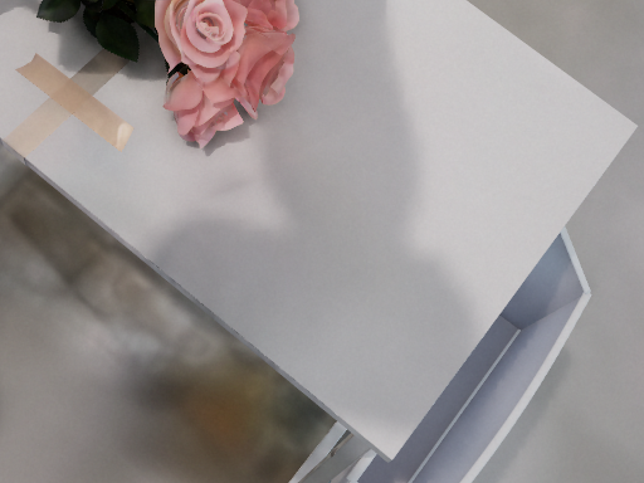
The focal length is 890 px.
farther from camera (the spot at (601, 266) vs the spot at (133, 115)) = the spot at (601, 266)
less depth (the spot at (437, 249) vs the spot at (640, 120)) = the spot at (437, 249)
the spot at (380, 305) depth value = 727 mm
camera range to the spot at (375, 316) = 723 mm
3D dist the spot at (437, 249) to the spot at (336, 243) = 86 mm
